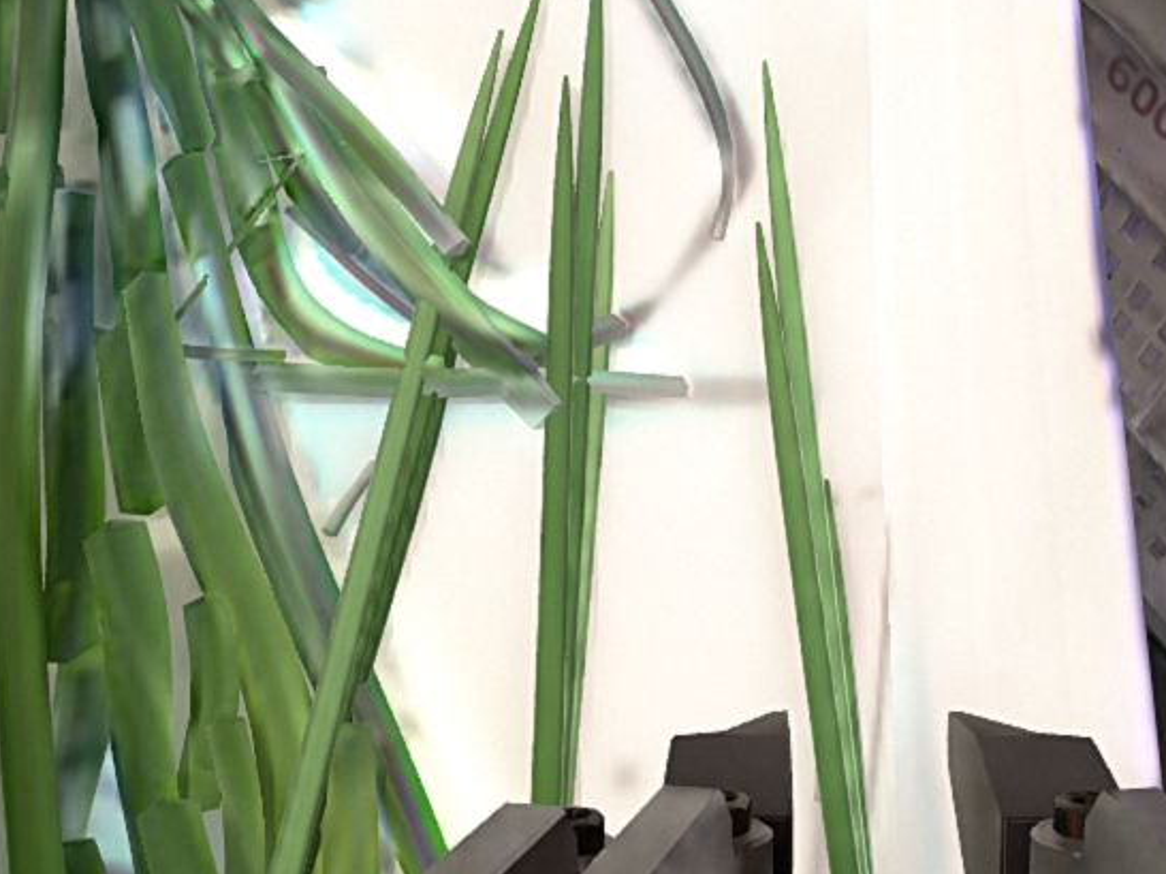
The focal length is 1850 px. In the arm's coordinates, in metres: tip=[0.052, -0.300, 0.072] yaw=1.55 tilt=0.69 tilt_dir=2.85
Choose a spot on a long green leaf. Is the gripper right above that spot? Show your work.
Long green leaf: pixel (789, 347)
Spot straight below the gripper: (784, 851)
Error right in the image ≈ 0.000 m
Error up in the image ≈ 0.086 m
Image right, in the arm's axes = (cos(yaw), sin(yaw)) = (cos(1.55), sin(1.55)) = (0.021, 1.000)
Image up, in the arm's axes = (-sin(yaw), cos(yaw)) = (-1.000, 0.021)
Move = error right · image right + error up · image up = 0.000 · (0.021, 1.000) + 0.086 · (-1.000, 0.021) = (-0.086, 0.002) m
Goal = tip + move = (0.052, -0.300) + (-0.086, 0.002) = (-0.034, -0.298) m
Distance to move = √((-0.086)² + 0.002²) = 0.086 m
Lined up (within 0.02 m)? 0.086 ≥ 0.02, so no
